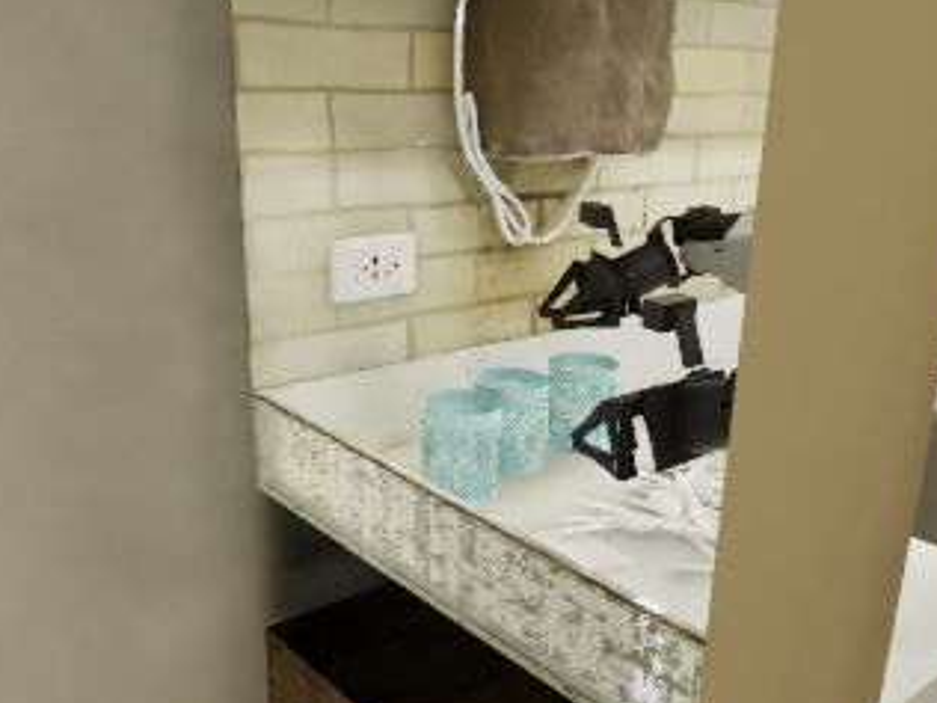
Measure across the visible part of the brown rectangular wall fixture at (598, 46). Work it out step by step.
True size: about 25.4 cm
Opposite edges: (466, 44), (673, 48)
Apparent size = sqrt((673 - 466)^2 + (48 - 44)^2) = 207 px
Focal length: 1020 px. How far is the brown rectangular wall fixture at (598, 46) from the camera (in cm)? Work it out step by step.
Depth = focal length * true size / apparent size = 1020 * 25.4 / 207 = 125.2 cm
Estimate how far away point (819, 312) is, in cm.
43.5
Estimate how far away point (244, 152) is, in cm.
105.8
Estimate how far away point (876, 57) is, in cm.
41.0
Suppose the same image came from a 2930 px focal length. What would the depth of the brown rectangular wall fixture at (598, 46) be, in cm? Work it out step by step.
Depth = focal length * true size / apparent size = 2930 * 25.4 / 207 = 359.5 cm
